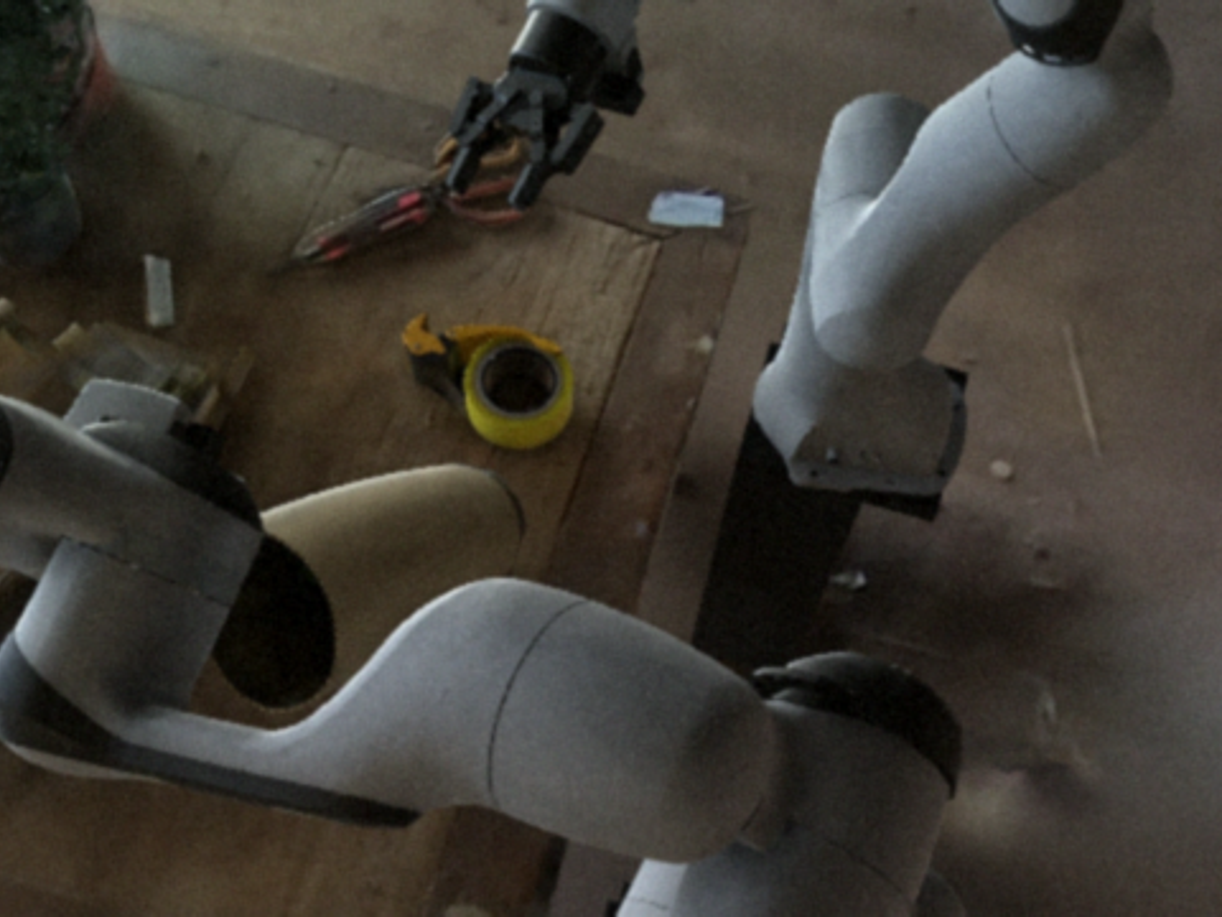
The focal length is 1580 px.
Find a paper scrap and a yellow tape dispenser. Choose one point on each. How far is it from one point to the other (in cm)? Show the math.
Paper scrap: at (673, 212), depth ≈ 174.9 cm
Yellow tape dispenser: at (497, 357), depth ≈ 159.8 cm
Difference in the image plane ≈ 24.2 cm
Depth difference = 174.9 - 159.8 = 15.1 cm
Distance = √(difference in the image plane² + depth difference²) = √(24.2² + 15.1²) = 28.5 cm
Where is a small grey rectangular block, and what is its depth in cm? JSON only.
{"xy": [156, 276], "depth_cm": 164.1}
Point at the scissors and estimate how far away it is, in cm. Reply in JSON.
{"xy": [490, 217], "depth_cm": 171.0}
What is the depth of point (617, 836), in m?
0.715
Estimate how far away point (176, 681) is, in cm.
84.1
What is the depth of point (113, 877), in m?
1.394
